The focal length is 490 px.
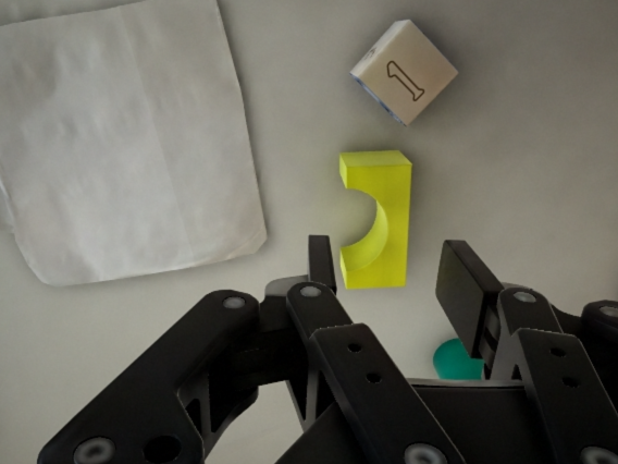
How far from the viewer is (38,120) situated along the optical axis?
0.226 meters

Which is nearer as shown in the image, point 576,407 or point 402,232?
point 576,407

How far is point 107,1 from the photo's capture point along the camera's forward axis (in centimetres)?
21.3

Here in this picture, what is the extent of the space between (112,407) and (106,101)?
0.179m

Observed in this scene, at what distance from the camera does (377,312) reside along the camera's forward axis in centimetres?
27.8

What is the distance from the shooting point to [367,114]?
23.7cm

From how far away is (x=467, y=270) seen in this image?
0.143 meters

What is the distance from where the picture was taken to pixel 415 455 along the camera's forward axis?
0.224 ft

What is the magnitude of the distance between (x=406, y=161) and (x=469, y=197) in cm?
5.3

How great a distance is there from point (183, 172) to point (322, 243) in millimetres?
111

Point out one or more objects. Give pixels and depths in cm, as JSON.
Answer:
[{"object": "white napkin", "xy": [98, 186], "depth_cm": 23.9}, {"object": "cube", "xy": [400, 86], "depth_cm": 20.4}, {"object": "yellow block", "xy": [391, 241], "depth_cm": 23.0}]

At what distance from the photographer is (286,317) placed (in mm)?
119

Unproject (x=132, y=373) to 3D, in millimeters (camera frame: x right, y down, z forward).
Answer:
(-32, 26, 89)

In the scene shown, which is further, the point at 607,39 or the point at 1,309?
the point at 1,309

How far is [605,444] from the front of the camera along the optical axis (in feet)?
0.239

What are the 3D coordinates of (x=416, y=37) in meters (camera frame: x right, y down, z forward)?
(0.042, -0.077, 0.198)

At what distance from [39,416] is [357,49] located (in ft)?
0.912
